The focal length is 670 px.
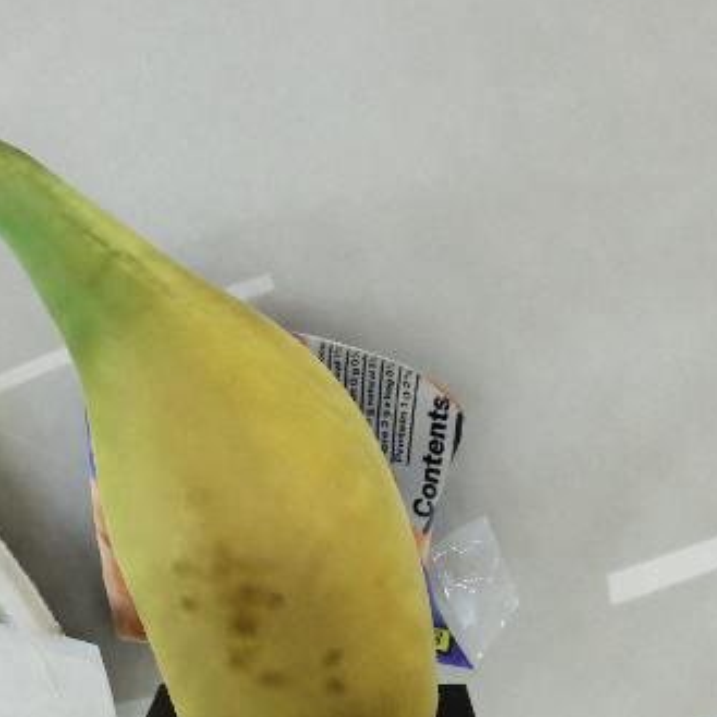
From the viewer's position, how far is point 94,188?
0.166 m

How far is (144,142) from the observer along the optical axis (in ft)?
0.541

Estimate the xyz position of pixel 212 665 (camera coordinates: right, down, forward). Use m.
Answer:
(-0.018, 0.036, 0.072)

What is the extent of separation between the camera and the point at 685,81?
166 millimetres

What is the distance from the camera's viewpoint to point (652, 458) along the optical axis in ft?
0.572

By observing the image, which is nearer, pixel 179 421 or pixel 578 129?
pixel 179 421

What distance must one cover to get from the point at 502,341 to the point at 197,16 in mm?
119

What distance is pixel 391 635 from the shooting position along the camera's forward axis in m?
0.078

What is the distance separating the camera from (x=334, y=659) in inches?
2.88

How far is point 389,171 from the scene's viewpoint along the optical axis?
0.167 meters

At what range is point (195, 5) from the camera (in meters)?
0.162

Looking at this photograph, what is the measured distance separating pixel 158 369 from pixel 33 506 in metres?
0.126

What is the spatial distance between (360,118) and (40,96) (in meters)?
0.088

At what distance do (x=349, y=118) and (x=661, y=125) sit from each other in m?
0.085

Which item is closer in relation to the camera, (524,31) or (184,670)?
(184,670)

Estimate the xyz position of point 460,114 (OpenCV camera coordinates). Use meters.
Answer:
(0.026, -0.064, 0.166)
